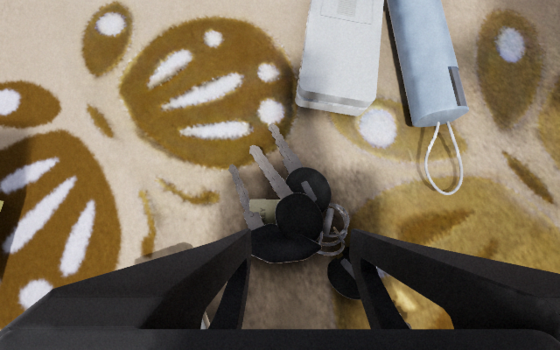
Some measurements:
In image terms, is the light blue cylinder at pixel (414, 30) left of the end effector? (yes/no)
No
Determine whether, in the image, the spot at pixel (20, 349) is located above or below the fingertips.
Below
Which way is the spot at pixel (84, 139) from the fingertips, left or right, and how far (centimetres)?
Left by 13.6 cm
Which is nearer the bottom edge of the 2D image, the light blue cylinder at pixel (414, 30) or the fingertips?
The fingertips
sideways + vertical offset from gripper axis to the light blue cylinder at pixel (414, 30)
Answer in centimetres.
Right by 7.8 cm / up by 10.9 cm
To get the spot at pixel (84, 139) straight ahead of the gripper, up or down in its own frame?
Up
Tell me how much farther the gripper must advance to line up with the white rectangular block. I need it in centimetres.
6.6 cm
